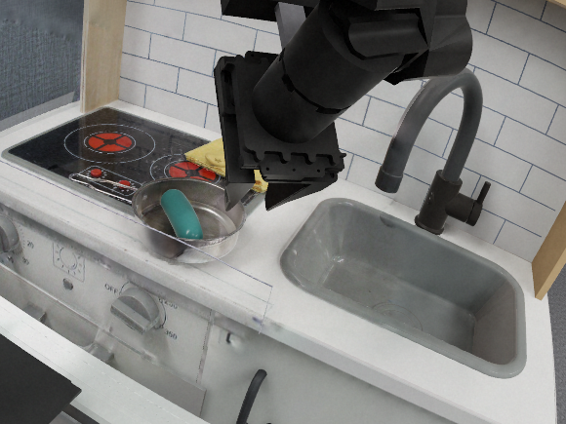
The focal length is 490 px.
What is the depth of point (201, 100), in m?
0.616
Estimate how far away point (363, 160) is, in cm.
55.3
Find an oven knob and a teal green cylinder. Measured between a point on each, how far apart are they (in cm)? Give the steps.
Oven knob: pixel (140, 310), depth ≈ 43.2 cm
Teal green cylinder: pixel (183, 212), depth ≈ 41.2 cm
Difference in the image plane ≈ 9.3 cm
Depth difference = 43.2 − 41.2 = 2.0 cm
Straight-line distance = √(difference in the image plane² + depth difference²) = √(9.3² + 2.0²) = 9.5 cm
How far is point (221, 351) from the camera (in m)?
0.430
